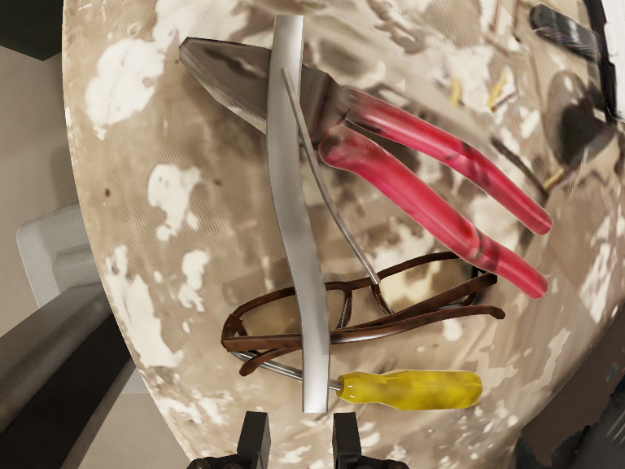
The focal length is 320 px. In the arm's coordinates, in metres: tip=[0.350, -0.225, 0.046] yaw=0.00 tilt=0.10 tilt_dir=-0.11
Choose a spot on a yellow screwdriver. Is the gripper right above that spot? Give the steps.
Yellow screwdriver: pixel (384, 389)
Where the gripper would land: (292, 345)
Error right in the image ≈ 0.046 m
Error up in the image ≈ -0.017 m
Image right, in the arm's axes = (cos(yaw), sin(yaw)) = (cos(0.00), sin(0.00)) = (1.000, 0.000)
Image up, in the arm's axes = (-sin(yaw), cos(yaw)) = (0.000, 1.000)
Move = error right × image right + error up × image up = 0.046 × (1.000, 0.000) + (-0.017) × (0.000, 1.000) = (0.046, -0.017) m
Goal = tip + move = (0.350, -0.225) + (0.046, -0.017) = (0.396, -0.242) m
Distance to move = √(0.046² + (-0.017)²) = 0.049 m
Lined up (within 0.02 m)? 0.049 ≥ 0.02, so no
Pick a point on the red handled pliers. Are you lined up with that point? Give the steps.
Red handled pliers: pixel (347, 150)
Where the gripper would land: (292, 345)
Error right in the image ≈ 0.020 m
Error up in the image ≈ 0.099 m
Image right, in the arm's axes = (cos(yaw), sin(yaw)) = (cos(0.00), sin(0.00)) = (1.000, 0.000)
Image up, in the arm's axes = (-sin(yaw), cos(yaw)) = (0.000, 1.000)
Move = error right × image right + error up × image up = 0.020 × (1.000, 0.000) + 0.099 × (0.000, 1.000) = (0.020, 0.099) m
Goal = tip + move = (0.350, -0.225) + (0.020, 0.099) = (0.370, -0.126) m
Distance to move = √(0.020² + 0.099²) = 0.101 m
Lined up (within 0.02 m)? 0.101 ≥ 0.02, so no
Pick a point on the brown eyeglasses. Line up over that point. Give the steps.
Brown eyeglasses: pixel (413, 282)
Where the gripper would land: (292, 345)
Error right in the image ≈ 0.062 m
Error up in the image ≈ 0.036 m
Image right, in the arm's axes = (cos(yaw), sin(yaw)) = (cos(0.00), sin(0.00)) = (1.000, 0.000)
Image up, in the arm's axes = (-sin(yaw), cos(yaw)) = (0.000, 1.000)
Move = error right × image right + error up × image up = 0.062 × (1.000, 0.000) + 0.036 × (0.000, 1.000) = (0.062, 0.036) m
Goal = tip + move = (0.350, -0.225) + (0.062, 0.036) = (0.412, -0.189) m
Distance to move = √(0.062² + 0.036²) = 0.072 m
Already lined up (within 0.02 m)? 0.072 ≥ 0.02, so no
